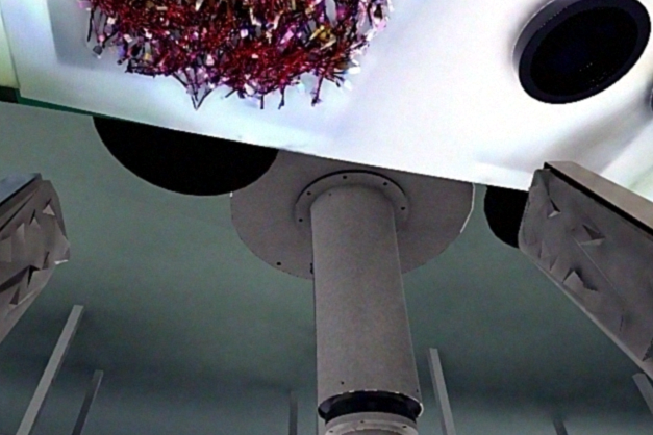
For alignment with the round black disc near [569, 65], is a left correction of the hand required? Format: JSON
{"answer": false}
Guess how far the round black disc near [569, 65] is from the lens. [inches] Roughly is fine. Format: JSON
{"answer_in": 10}
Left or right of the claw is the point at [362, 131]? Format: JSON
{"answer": "right"}
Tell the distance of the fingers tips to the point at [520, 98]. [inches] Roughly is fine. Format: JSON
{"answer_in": 10}
